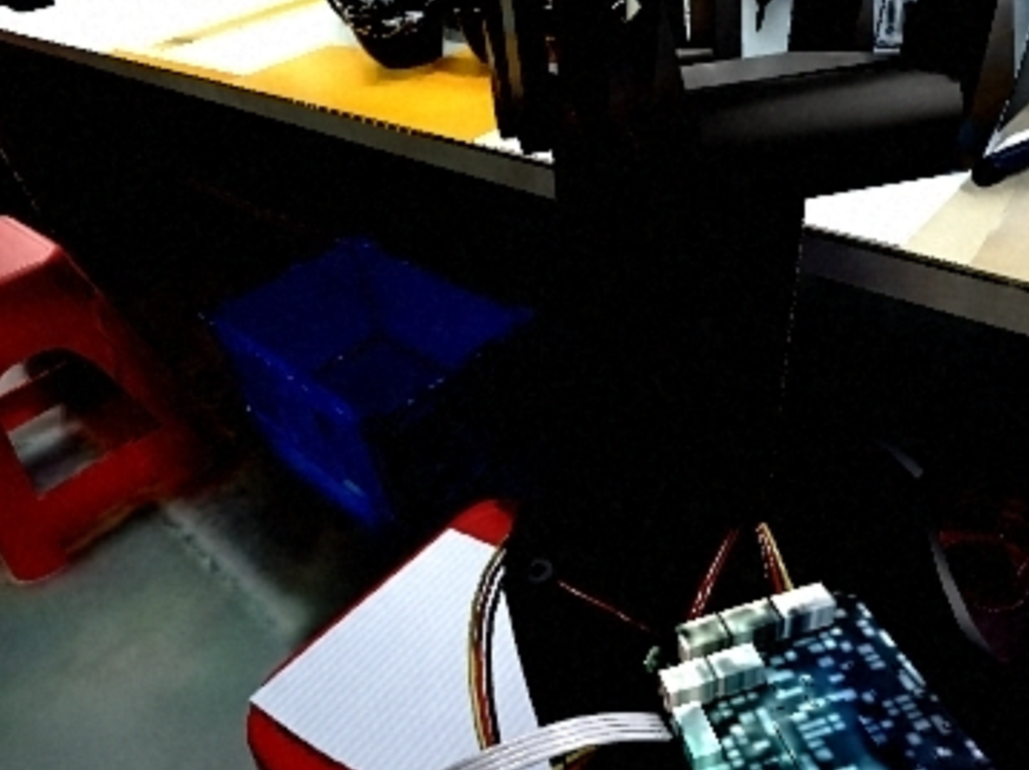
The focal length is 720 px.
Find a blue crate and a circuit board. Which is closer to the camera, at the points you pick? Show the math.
Blue crate: at (415, 351), depth ≈ 159.4 cm
Circuit board: at (786, 719), depth ≈ 9.8 cm
Compare the depths: 9.8 < 159.4
Answer: circuit board
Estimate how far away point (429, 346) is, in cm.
153.0
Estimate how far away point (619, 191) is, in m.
0.067
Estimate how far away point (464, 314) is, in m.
1.357
